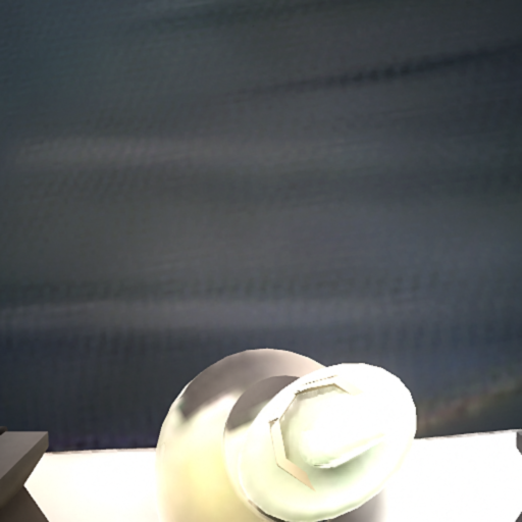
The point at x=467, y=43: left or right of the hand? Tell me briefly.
Going by the photo, right.

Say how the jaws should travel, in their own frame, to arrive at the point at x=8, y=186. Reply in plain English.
109 mm to the left, 61 mm up and 134 mm forward in the hand's frame.

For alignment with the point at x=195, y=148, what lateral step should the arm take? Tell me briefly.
Approximately 31 mm to the left.

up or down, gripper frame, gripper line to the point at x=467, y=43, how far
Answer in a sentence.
That's 126 mm up, gripper frame.

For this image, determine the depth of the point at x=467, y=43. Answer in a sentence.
That's 270 mm.

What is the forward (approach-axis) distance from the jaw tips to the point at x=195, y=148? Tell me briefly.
Around 136 mm forward.

